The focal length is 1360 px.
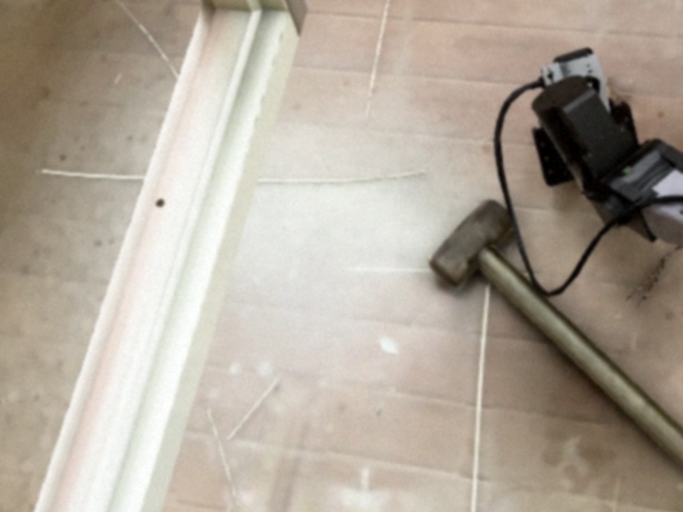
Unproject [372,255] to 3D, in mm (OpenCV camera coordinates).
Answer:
(34, -1, 1508)

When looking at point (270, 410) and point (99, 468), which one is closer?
point (99, 468)

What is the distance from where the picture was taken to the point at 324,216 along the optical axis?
1536mm

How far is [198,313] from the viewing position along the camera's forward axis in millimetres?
986

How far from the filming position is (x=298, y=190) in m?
1.555

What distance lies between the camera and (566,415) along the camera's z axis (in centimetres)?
140.3

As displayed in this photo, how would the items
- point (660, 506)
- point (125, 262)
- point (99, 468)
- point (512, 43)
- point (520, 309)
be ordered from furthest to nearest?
point (512, 43) → point (520, 309) → point (660, 506) → point (125, 262) → point (99, 468)

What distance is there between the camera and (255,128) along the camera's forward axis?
1.042 meters

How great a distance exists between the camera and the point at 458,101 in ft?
5.134

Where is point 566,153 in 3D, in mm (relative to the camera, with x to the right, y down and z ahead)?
(217, -99, 1330)

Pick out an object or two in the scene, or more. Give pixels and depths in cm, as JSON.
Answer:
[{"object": "sledgehammer", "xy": [680, 444], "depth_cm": 134.4}, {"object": "long white beam", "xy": [164, 336], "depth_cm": 98.3}]

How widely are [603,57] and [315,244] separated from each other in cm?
38.9

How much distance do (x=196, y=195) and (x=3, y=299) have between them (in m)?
0.623

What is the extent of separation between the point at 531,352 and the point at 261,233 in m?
0.331

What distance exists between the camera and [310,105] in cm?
159.6

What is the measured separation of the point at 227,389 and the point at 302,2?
0.516 m

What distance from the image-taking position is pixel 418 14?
1.620 m

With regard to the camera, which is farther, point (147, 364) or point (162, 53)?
point (162, 53)
